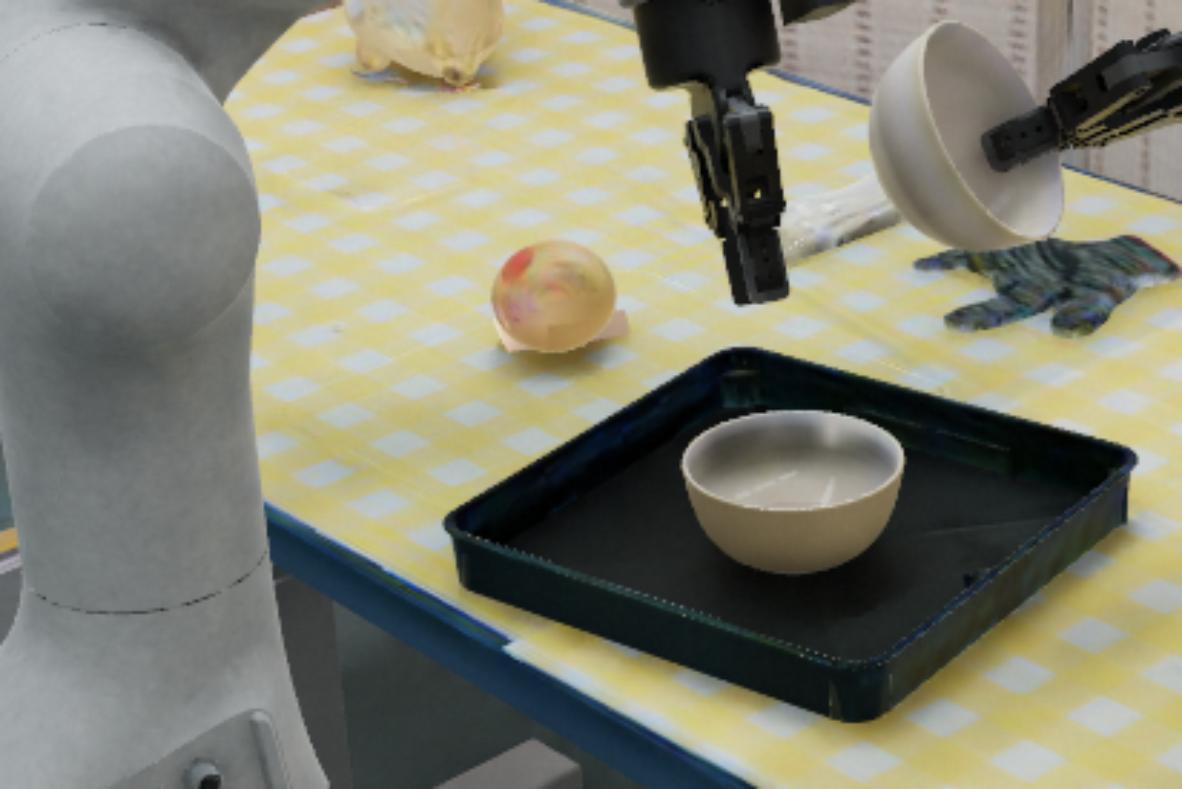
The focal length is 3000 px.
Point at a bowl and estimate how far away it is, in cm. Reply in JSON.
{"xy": [945, 162], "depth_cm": 141.9}
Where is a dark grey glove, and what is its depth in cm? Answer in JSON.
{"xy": [1037, 276], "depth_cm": 190.6}
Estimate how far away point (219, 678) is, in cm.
132.2
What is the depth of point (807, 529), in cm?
154.6
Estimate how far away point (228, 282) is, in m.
1.18
